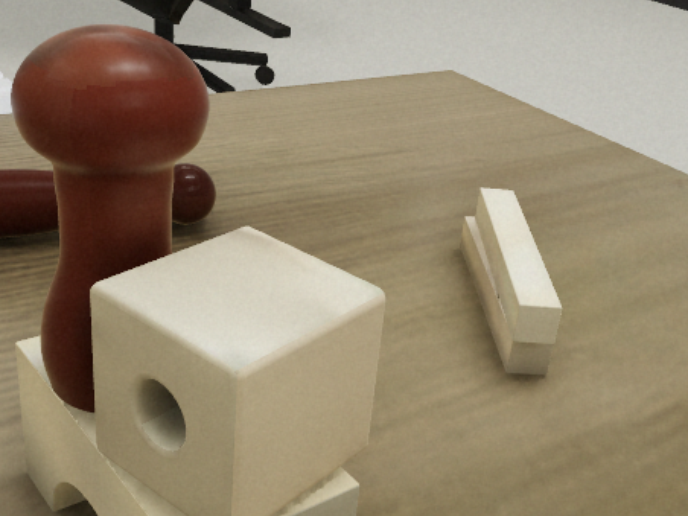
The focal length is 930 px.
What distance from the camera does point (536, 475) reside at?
19.0 cm

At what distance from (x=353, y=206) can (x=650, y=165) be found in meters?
0.135

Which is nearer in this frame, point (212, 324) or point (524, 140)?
point (212, 324)

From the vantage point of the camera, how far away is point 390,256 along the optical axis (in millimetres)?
274

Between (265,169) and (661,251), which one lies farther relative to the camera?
(265,169)

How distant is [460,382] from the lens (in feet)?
0.716

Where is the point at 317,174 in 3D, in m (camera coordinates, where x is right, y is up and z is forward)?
(-0.009, 0.029, 0.326)

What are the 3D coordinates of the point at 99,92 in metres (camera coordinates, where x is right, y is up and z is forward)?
(-0.032, 0.022, 0.124)

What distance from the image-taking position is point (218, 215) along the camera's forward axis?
0.949ft

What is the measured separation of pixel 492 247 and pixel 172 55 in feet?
0.443

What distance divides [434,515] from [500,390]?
47mm

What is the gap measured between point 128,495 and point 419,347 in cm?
10.8

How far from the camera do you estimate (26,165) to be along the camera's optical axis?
1.020 ft

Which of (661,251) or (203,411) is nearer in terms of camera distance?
(203,411)

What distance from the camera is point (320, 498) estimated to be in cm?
13.6

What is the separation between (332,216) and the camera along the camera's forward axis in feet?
0.970

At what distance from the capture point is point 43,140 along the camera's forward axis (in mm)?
127
